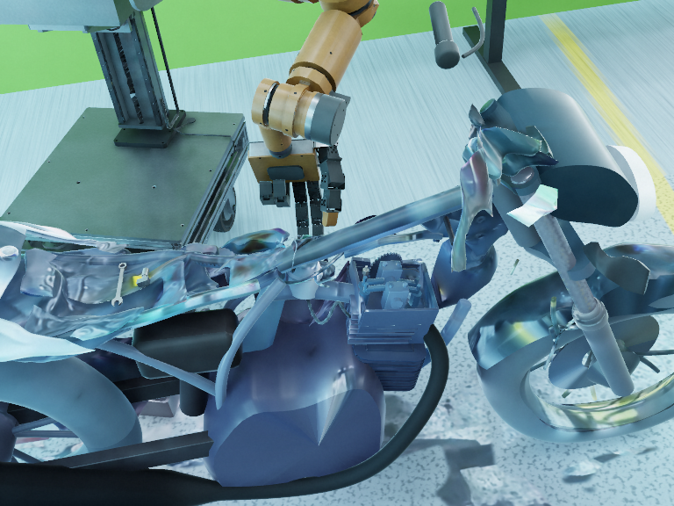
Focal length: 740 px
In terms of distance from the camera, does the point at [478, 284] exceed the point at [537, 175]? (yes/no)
Yes.
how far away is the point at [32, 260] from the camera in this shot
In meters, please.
1.32 m.
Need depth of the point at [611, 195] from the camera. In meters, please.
1.17 m.
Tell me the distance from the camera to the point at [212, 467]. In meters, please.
1.50 m.
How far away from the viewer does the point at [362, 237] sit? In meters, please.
1.30 m.
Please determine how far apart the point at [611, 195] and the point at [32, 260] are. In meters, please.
0.99 m.
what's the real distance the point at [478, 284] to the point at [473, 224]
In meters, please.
0.19 m.
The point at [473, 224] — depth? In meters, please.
1.34 m.
